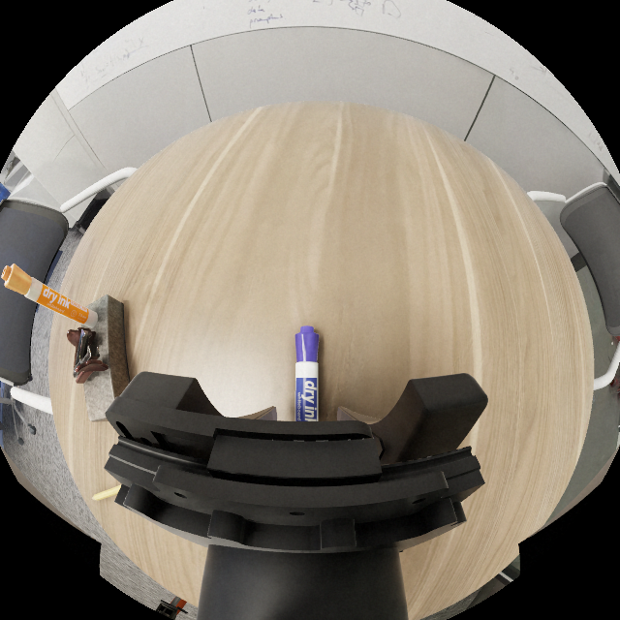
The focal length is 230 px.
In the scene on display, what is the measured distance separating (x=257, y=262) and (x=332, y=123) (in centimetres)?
31.6

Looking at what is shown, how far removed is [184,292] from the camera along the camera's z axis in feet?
0.691

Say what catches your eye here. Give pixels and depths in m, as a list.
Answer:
- orange marker (50, 296): 0.109 m
- blue marker (304, 372): 0.169 m

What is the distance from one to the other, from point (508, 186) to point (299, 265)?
0.446 meters

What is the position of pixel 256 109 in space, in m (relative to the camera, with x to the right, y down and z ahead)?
(-0.112, -0.416, 0.351)

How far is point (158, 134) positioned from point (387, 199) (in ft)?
4.081

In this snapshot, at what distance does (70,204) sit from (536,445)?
106.6cm

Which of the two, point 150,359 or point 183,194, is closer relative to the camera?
point 150,359

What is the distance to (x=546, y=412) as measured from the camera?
6.35 inches

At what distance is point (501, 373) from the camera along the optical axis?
0.182m

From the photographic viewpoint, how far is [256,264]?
0.220 metres

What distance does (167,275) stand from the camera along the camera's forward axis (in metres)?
0.217

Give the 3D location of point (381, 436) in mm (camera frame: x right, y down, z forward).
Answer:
(23, 41, 66)

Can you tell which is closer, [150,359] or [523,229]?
[150,359]

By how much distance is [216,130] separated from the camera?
323 millimetres

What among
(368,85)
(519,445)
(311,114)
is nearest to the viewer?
(519,445)

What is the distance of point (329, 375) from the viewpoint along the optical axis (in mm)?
186

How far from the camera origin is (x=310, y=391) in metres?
0.165
